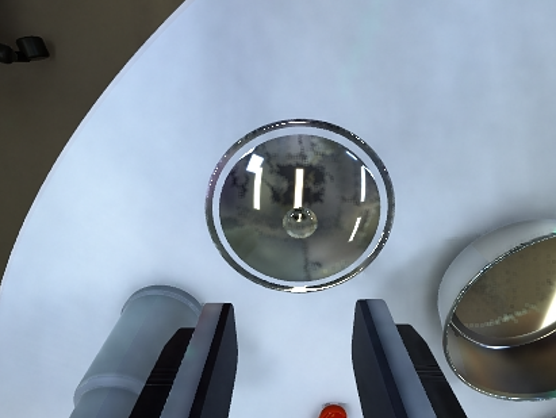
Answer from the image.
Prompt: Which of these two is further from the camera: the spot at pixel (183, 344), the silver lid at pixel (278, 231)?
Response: The silver lid at pixel (278, 231)

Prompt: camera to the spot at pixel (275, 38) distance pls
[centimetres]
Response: Roughly 12.2cm

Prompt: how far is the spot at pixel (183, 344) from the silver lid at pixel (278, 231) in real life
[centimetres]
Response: Roughly 8.3cm

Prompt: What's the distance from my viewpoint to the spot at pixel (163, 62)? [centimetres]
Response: Roughly 12.8cm

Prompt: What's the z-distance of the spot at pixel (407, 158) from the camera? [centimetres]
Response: Roughly 13.9cm

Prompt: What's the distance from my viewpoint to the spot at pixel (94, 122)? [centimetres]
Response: Roughly 13.9cm

